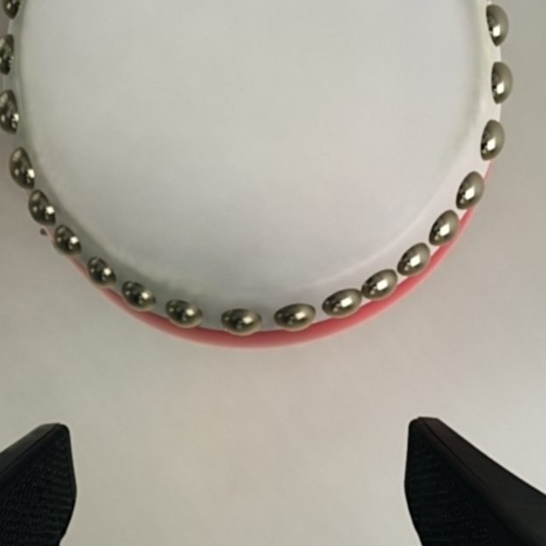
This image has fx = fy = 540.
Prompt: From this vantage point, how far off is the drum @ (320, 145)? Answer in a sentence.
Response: From the lens, the drum @ (320, 145) is about 0.121 m away.

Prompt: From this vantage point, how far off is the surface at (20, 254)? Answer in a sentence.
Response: From the lens, the surface at (20, 254) is about 0.226 m away.

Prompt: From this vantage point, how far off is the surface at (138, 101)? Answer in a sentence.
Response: From the lens, the surface at (138, 101) is about 0.120 m away.

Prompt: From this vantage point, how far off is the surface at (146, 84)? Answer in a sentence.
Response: From the lens, the surface at (146, 84) is about 0.120 m away.

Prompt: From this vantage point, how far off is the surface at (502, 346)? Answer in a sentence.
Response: From the lens, the surface at (502, 346) is about 0.226 m away.

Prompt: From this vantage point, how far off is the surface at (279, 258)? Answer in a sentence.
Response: From the lens, the surface at (279, 258) is about 0.121 m away.

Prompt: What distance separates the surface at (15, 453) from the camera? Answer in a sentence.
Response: The surface at (15, 453) has a depth from the camera of 0.102 m.

